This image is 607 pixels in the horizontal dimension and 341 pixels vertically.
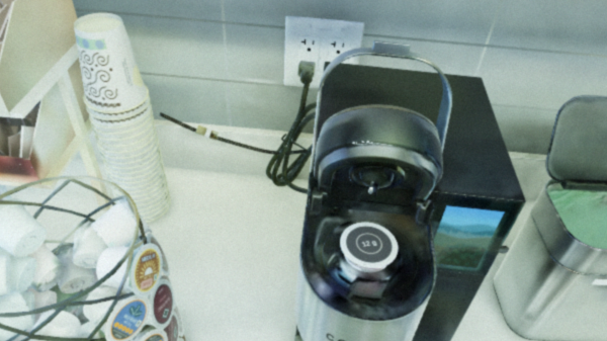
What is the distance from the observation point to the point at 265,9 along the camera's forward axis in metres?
0.698

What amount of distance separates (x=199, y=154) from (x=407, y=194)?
1.767 ft

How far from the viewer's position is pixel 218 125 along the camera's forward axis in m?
0.851

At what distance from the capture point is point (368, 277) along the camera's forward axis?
39.9cm

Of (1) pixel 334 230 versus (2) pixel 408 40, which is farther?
(2) pixel 408 40

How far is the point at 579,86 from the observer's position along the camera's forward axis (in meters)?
0.741

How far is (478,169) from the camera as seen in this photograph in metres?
0.453

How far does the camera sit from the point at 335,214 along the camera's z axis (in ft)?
1.480

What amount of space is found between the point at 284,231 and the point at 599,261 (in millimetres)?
463

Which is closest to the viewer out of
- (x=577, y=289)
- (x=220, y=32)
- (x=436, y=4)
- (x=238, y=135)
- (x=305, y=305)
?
(x=305, y=305)

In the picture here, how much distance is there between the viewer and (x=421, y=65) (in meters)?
0.738

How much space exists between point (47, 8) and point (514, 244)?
2.360ft

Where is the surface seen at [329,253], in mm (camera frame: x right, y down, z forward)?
(23, 73, 411)

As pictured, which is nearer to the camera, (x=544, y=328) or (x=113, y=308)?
(x=113, y=308)

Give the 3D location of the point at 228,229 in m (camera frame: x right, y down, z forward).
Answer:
(-0.130, 0.101, 0.804)

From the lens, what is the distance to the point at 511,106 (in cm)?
77.6

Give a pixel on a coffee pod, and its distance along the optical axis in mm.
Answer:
(133, 306), 445 mm

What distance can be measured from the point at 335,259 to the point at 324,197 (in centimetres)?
6.6
